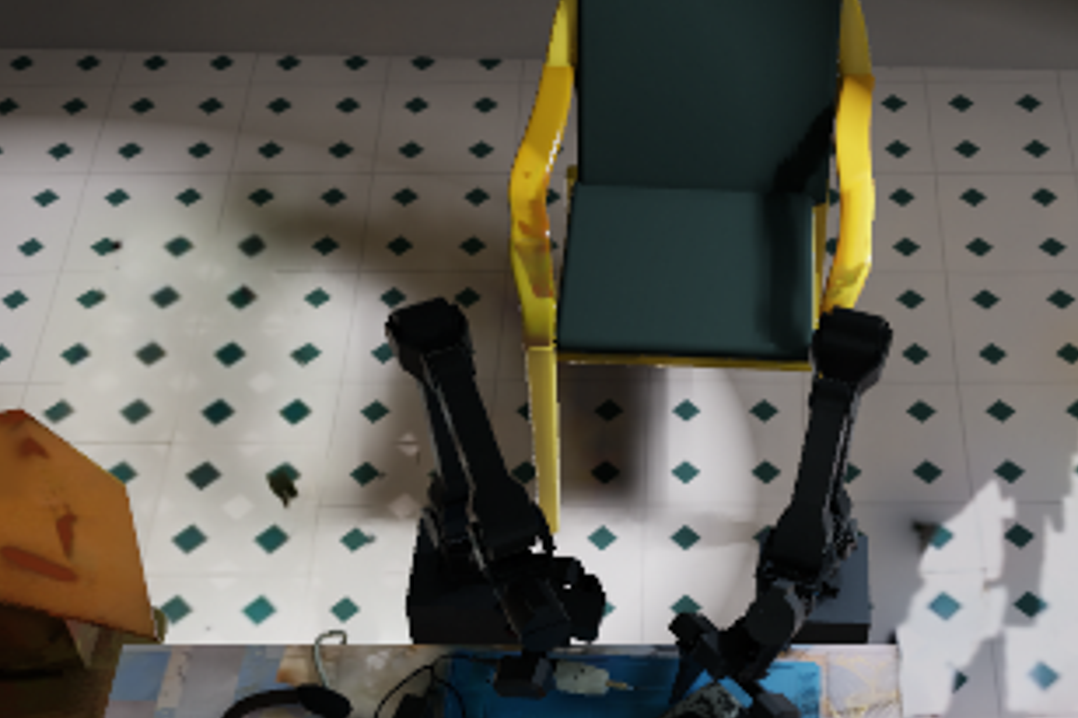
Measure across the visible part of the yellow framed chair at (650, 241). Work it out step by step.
Physical size: about 56.6 cm
Edges: (508, 241), (871, 241)
Size in pixels = 871 - 508 = 363 px
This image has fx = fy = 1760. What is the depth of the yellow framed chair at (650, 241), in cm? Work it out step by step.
Distance = focal length * physical size / size in pixels = 1760 * 56.6 / 363 = 274.4 cm
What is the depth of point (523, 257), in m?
2.75
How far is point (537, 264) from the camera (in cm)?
275.1
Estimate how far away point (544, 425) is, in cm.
294.5
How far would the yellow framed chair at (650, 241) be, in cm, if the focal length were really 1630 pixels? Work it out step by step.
Distance = focal length * physical size / size in pixels = 1630 * 56.6 / 363 = 254.2 cm
